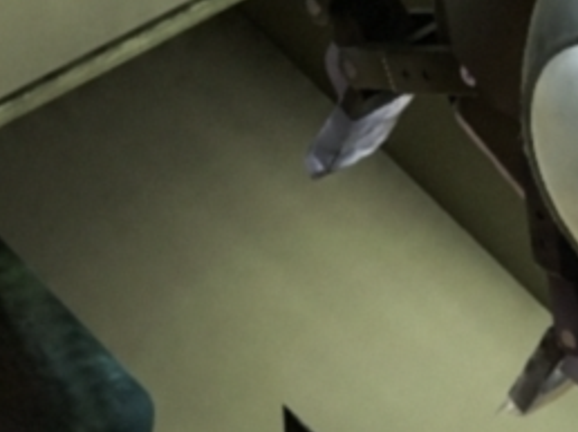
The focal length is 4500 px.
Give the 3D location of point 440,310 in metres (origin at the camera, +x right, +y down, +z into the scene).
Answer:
(0.053, 0.033, 1.585)

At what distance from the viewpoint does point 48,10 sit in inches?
47.53

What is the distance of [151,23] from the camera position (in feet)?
4.100

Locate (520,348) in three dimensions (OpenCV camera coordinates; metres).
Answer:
(0.081, 0.046, 1.577)

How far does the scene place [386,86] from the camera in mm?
1157

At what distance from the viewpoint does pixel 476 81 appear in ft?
3.545

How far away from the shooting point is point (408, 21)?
1172mm

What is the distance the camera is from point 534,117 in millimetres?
905

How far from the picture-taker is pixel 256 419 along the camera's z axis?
154.6 cm

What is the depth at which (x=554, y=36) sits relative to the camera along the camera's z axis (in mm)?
889

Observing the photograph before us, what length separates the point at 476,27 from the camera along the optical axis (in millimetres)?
1070

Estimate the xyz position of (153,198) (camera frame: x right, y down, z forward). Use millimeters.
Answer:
(-48, -6, 1608)

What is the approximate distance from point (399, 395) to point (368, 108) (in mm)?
391
